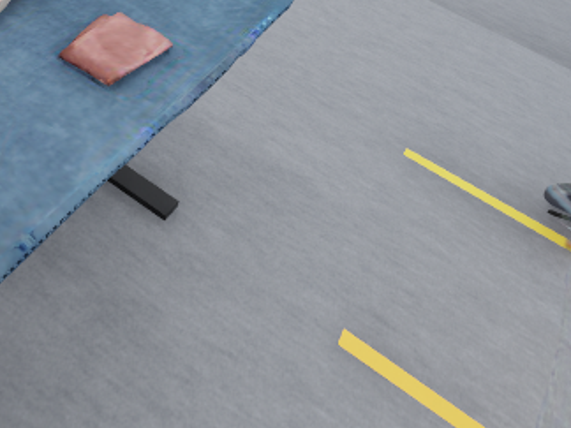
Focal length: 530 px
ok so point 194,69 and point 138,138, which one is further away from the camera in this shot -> Point 194,69
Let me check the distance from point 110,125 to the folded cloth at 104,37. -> 16.8 cm
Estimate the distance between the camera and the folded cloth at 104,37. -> 77.3 cm
